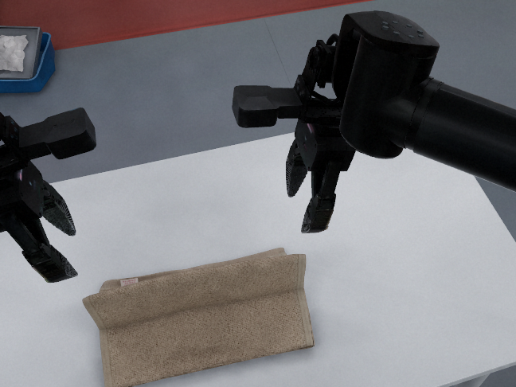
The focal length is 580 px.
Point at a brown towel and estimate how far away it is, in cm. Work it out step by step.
Location: (141, 309)
Opposite edges: (99, 338), (304, 292)
Size in pixels = √((304 - 99)² + (338 - 292)²) = 210 px
Actual size ≈ 33.3 cm
Distance from the camera = focal length × actual size / size in pixels = 580 × 33.3 / 210 = 92.0 cm
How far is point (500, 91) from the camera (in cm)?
250.5
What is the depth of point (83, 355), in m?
0.94
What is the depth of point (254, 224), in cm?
109.7
